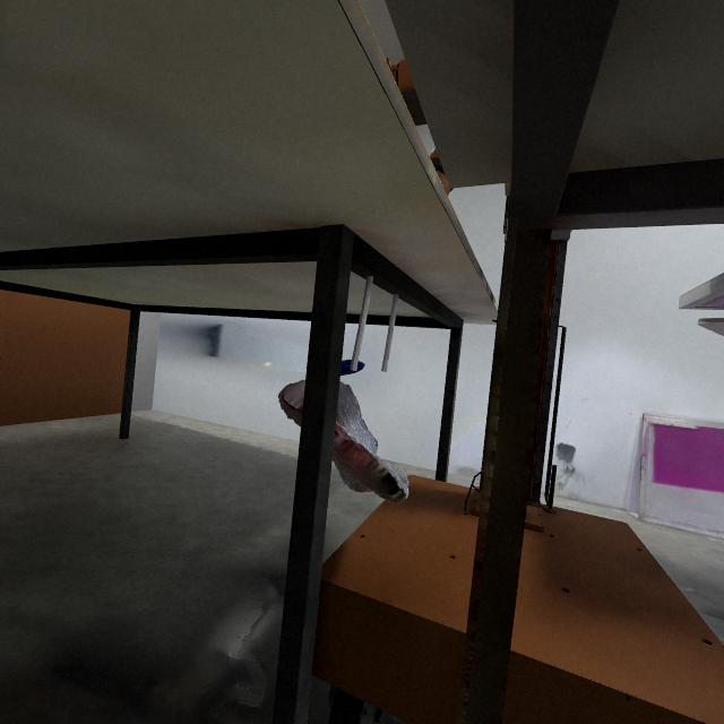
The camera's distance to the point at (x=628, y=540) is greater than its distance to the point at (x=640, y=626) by two hundred eighty-nine millimetres.
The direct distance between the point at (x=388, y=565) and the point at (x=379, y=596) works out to eighty-eight millimetres.
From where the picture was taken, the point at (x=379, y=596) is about five hundred thirty-seven millimetres away.
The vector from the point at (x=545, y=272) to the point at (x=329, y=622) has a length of five hundred eighty-five millimetres.
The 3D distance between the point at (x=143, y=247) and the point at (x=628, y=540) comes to one thousand two hundred thirty-four millimetres.
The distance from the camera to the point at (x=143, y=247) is seven hundred thirteen millimetres.
